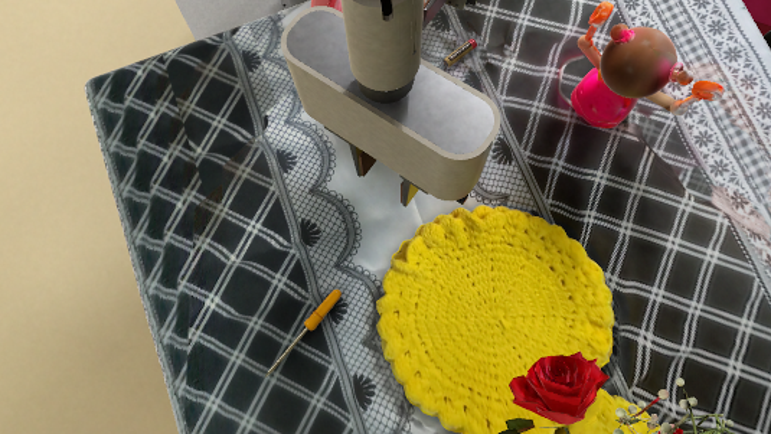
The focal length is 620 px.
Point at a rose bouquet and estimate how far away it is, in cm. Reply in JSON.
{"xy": [559, 377], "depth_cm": 57.4}
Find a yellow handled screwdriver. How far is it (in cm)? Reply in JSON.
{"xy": [332, 302], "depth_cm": 76.8}
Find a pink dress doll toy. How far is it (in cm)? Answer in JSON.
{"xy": [647, 54], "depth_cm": 65.0}
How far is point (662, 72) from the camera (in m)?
0.654
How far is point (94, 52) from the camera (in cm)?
173.2
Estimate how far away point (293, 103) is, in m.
0.844
